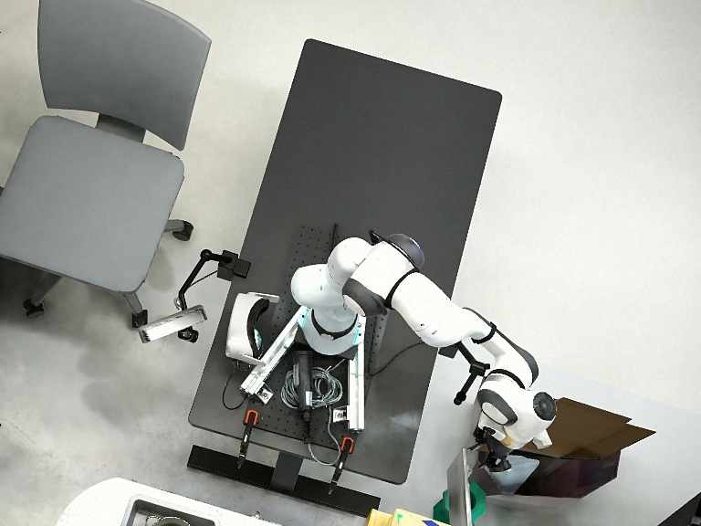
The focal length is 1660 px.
What's the distance to the grey cable located at column 318, row 371 from the camera position (feet)? No need to be exact. Number only.
15

does the chair located at column 136, row 86 exceed 30 feet in distance from the camera
Reply YES or NO.
NO

What's the depth to the point at column 460, row 424 (feet)? No need to be exact. Number only.
17

Camera distance of the door located at column 456, row 492 (feet)? No need to be exact. Number only.
14

Is the point at column 542, row 254 set back farther from the camera than the white vr headset located at column 244, row 326? Reply YES or NO.
YES

I'm wondering how far the chair located at column 136, row 86 is from the door located at column 456, row 492. [feet] No need to be exact. Number only.
5

